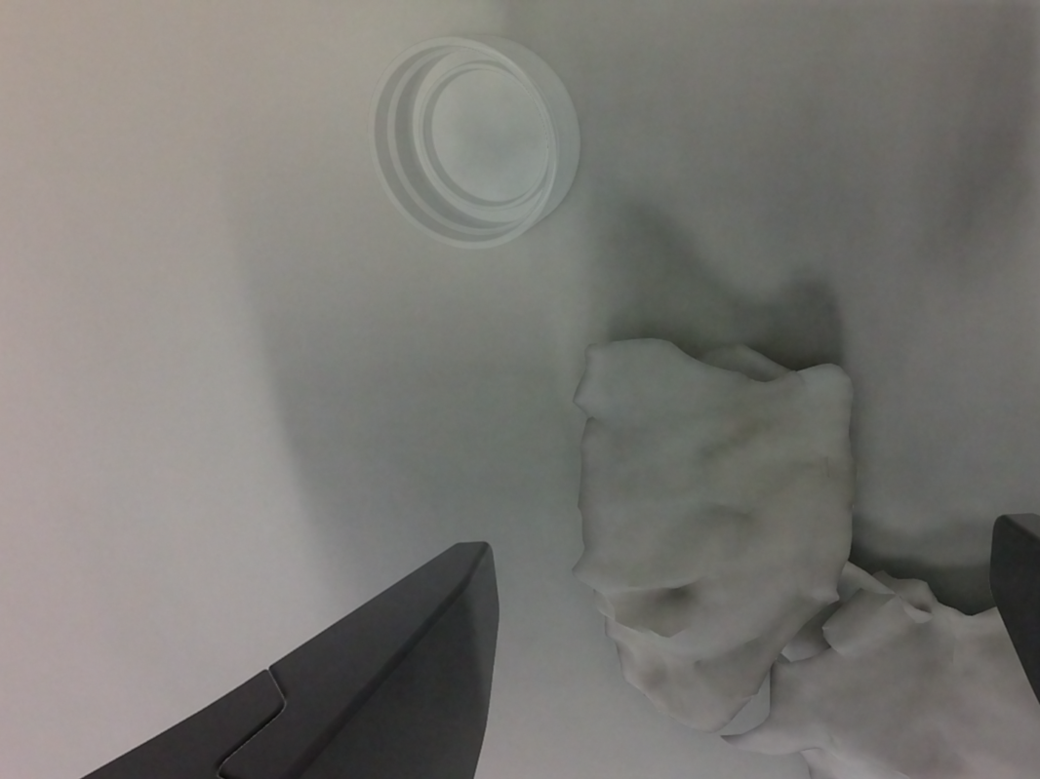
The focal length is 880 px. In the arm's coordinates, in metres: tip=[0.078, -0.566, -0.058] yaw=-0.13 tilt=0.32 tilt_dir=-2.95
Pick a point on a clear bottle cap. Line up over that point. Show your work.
Clear bottle cap: pixel (457, 159)
Spot straight below the gripper: (779, 450)
Offset right in the picture ≈ -0.054 m
Offset up in the picture ≈ 0.041 m
Picture right, in the arm's axes = (cos(yaw), sin(yaw)) = (cos(-0.13), sin(-0.13)) = (0.992, -0.130)
Picture up, in the arm's axes = (-sin(yaw), cos(yaw)) = (0.130, 0.992)
Move = offset right × picture right + offset up × picture up = -0.054 × (0.992, -0.130) + 0.041 × (0.130, 0.992) = (-0.048, 0.048) m
New position = tip + move = (0.078, -0.566) + (-0.048, 0.048) = (0.030, -0.518) m
Distance to move = √((-0.048)² + 0.048²) = 0.068 m
Lined up to begin with (within 0.02 m)? 0.068 ≥ 0.02, so no
